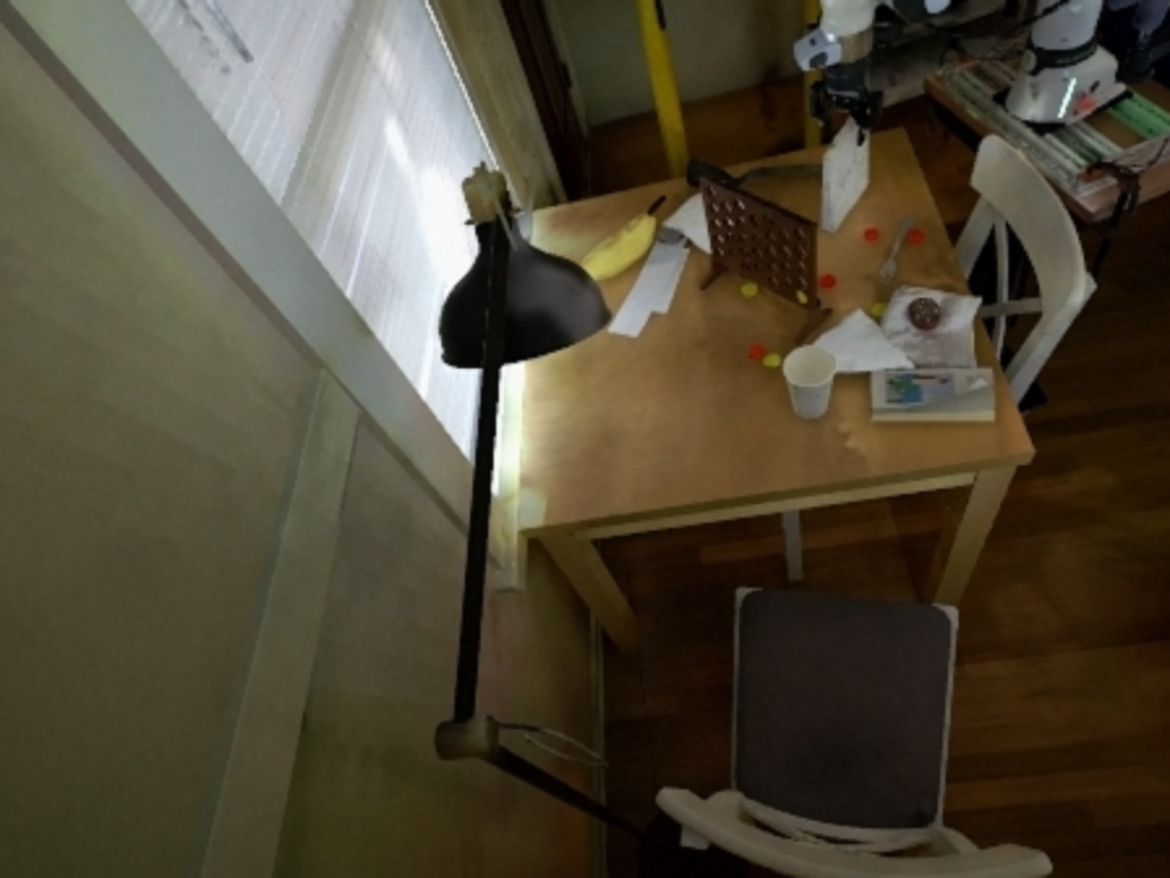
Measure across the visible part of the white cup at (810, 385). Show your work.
Actual size: about 12.5 cm
Endpoints: (810, 344), (810, 417)
Size in the image = 417 - 344 = 73 px
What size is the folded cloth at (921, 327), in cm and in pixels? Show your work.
Actual size: about 16.1 cm
Endpoints: (880, 324), (973, 331)
Size in the image = sqrt((973 - 880)^2 + (331 - 324)^2) = 93 px
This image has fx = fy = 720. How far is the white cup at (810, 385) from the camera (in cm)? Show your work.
Distance = focal length * actual size / size in the image = 720 * 12.5 / 73 = 123.3 cm
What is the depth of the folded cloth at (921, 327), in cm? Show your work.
Distance = focal length * actual size / size in the image = 720 * 16.1 / 93 = 124.6 cm
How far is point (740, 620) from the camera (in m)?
1.415
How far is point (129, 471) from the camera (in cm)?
57.3
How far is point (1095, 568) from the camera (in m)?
1.781
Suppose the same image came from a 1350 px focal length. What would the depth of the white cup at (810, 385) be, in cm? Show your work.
Distance = focal length * actual size / size in the image = 1350 * 12.5 / 73 = 231.2 cm
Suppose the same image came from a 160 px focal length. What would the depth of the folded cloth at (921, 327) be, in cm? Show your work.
Distance = focal length * actual size / size in the image = 160 * 16.1 / 93 = 27.7 cm
